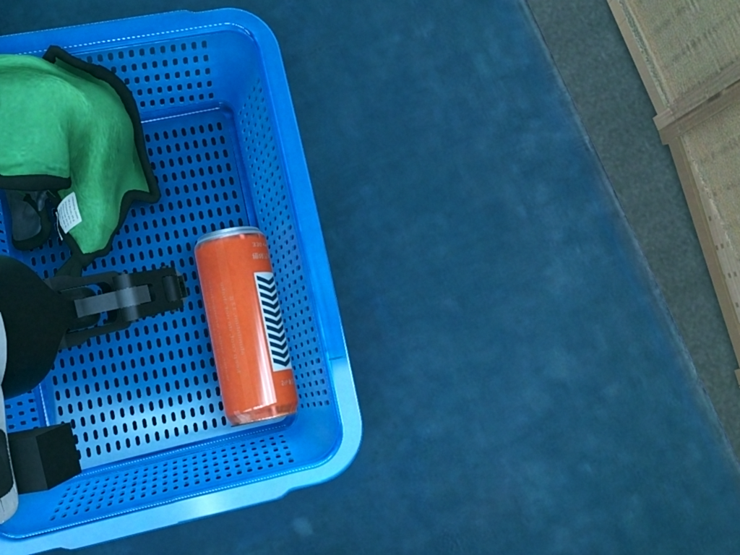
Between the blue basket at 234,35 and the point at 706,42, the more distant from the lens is the point at 706,42.
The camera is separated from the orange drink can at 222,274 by sixty-two centimetres.
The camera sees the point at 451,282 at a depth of seventy-one centimetres.
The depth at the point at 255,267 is sixty-three centimetres.
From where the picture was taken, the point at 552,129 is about seventy-five centimetres away.
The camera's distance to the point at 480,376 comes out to seventy centimetres.
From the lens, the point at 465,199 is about seventy-two centimetres away.
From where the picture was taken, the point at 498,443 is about seventy centimetres away.
